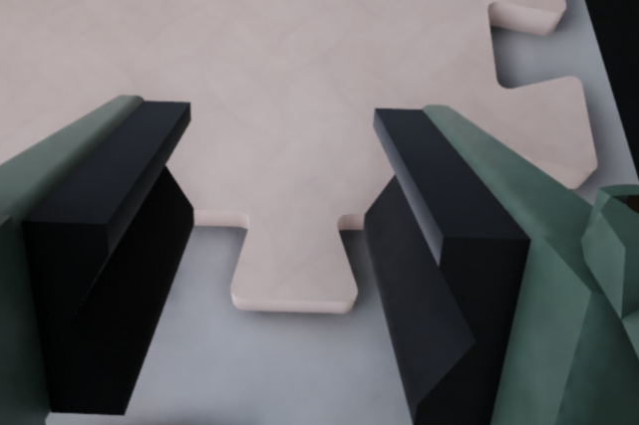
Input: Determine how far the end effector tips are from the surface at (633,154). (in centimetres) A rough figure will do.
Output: 31cm
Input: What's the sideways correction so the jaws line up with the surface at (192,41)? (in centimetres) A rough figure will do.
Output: 2cm left
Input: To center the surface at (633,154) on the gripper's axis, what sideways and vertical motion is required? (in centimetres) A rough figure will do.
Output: 19cm right; 7cm down
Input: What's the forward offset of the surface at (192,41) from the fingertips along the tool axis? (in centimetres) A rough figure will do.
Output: 7cm
